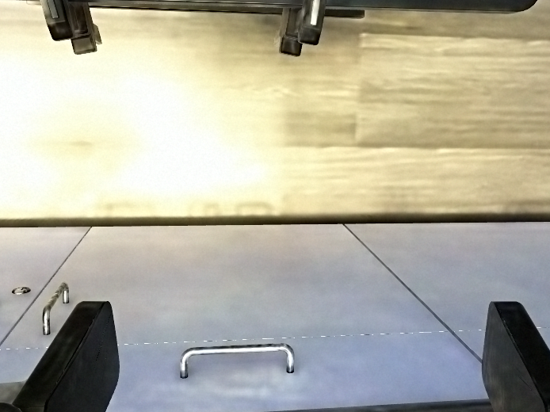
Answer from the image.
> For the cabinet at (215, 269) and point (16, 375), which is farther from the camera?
My answer is the cabinet at (215, 269).
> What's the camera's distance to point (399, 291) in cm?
Maybe 84.9 centimetres.
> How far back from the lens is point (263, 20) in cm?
It's about 126.4 centimetres away.
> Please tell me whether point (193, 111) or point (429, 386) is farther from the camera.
Point (193, 111) is the farther one.
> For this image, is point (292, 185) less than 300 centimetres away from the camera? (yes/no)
Yes
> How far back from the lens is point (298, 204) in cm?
Looks like 134.3 centimetres.
